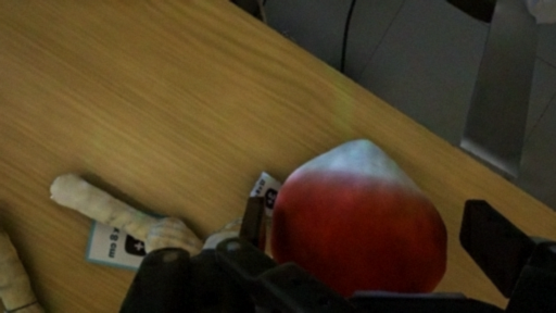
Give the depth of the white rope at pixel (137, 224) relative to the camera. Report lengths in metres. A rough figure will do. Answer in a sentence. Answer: By my estimate, the white rope at pixel (137, 224) is 0.19 m from the camera.
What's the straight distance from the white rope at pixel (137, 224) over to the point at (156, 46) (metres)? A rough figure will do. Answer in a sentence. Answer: The Euclidean distance from the white rope at pixel (137, 224) to the point at (156, 46) measures 0.10 m.
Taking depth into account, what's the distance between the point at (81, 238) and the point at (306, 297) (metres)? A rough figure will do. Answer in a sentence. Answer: A string stretched from the point at (81, 238) to the point at (306, 297) would measure 0.17 m.
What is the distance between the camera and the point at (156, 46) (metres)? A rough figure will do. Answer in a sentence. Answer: The point at (156, 46) sits 0.20 m from the camera.
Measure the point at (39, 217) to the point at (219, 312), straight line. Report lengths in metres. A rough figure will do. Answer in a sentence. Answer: The point at (219, 312) lies at a distance from the point at (39, 217) of about 0.15 m.
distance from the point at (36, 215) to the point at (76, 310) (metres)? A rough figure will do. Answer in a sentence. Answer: The estimated distance from the point at (76, 310) to the point at (36, 215) is 0.06 m.
